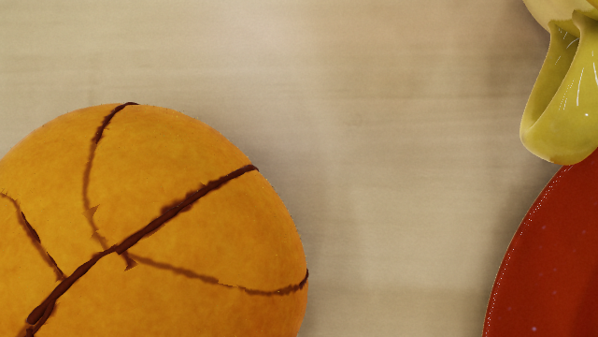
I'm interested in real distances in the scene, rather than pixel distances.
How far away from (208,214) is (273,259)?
30 millimetres

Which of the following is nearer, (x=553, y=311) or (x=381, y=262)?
(x=553, y=311)

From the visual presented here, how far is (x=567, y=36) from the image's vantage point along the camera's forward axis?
22.8cm

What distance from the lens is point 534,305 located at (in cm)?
25.3

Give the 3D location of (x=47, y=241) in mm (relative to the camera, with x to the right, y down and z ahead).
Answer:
(-79, 23, 202)

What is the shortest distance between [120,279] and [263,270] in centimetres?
4.8

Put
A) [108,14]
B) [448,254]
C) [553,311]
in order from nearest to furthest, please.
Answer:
[553,311] < [448,254] < [108,14]

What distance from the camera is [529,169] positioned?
0.881 feet

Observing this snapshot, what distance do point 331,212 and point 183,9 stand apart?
114 mm

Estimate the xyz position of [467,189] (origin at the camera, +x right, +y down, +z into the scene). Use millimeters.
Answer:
(72, 9, 275)

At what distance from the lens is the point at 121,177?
0.21 meters

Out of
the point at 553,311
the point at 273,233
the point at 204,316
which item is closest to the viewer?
the point at 204,316

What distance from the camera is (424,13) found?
0.27 m

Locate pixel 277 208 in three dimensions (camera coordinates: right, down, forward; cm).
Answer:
(-0.8, 1.5, 24.1)

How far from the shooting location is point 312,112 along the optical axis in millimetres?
286

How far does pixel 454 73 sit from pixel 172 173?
0.423ft

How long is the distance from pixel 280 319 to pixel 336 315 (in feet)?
0.23

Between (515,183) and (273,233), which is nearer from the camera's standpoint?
(273,233)

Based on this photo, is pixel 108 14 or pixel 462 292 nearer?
pixel 462 292

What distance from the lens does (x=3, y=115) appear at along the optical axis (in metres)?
0.32

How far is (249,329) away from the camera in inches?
8.54

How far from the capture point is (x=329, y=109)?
0.28 m

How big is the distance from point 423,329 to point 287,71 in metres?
0.13
